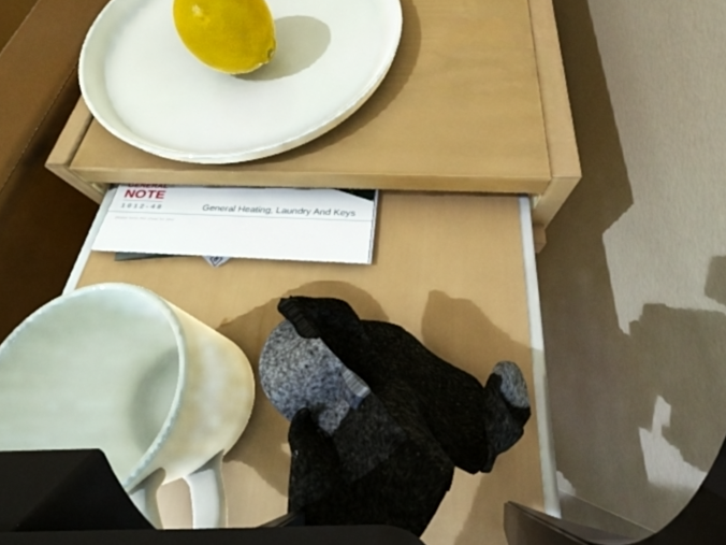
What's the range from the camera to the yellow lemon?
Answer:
26.2 cm
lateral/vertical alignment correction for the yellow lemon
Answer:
Left: 12.3 cm, then up: 19.6 cm
